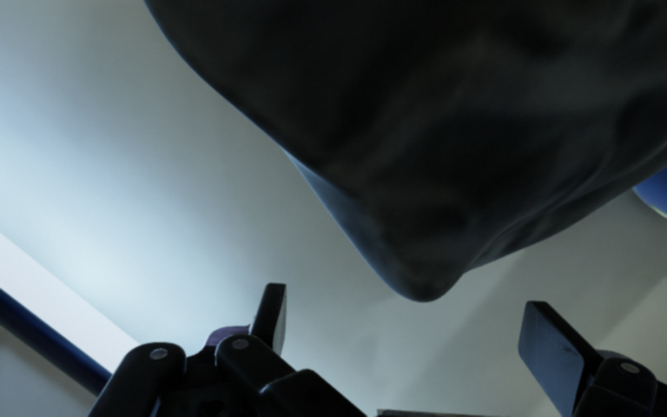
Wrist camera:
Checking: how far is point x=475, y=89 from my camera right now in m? 0.115 m
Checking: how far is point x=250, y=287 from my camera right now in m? 0.281 m
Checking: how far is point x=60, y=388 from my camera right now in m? 0.252 m
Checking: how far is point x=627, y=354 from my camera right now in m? 0.270 m
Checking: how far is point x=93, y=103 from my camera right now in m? 0.246 m
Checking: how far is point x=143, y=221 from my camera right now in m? 0.271 m
